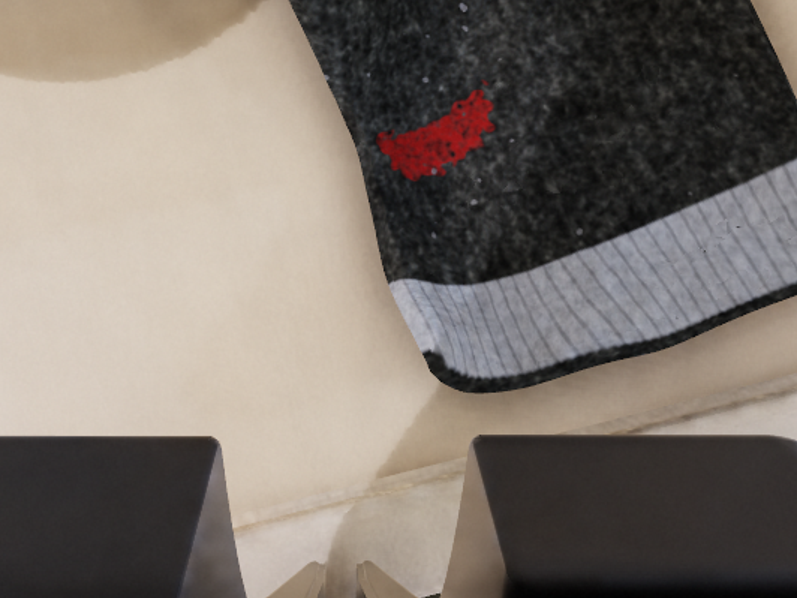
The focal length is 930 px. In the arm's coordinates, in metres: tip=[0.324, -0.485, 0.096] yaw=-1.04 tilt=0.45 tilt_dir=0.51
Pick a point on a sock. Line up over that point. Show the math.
Sock: pixel (662, 192)
Going straight down, the gripper lands at: (340, 572)
Offset right in the image ~ 0.050 m
Offset up in the image ~ 0.066 m
Image right, in the arm's axes = (cos(yaw), sin(yaw)) = (cos(-1.04), sin(-1.04)) = (0.506, -0.862)
Image up, in the arm's axes = (-sin(yaw), cos(yaw)) = (0.862, 0.506)
Move = offset right * image right + offset up * image up = 0.050 * (0.506, -0.862) + 0.066 * (0.862, 0.506) = (0.082, -0.010) m
Target = tip + move = (0.324, -0.485) + (0.082, -0.010) = (0.406, -0.495) m
Distance to move = sqrt(0.082**2 + (-0.010)**2) = 0.083 m
Already lined up (within 0.02 m)? 0.083 >= 0.02, so no
